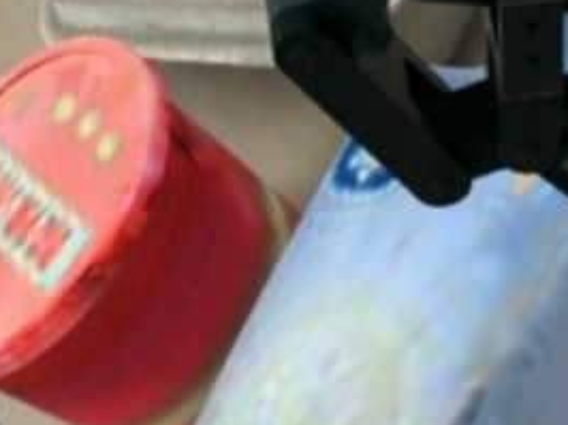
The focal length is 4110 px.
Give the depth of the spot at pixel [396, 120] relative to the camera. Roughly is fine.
About 0.81 meters
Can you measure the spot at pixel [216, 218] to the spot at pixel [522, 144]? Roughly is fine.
About 0.34 meters
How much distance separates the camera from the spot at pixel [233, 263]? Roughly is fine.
About 1.15 meters
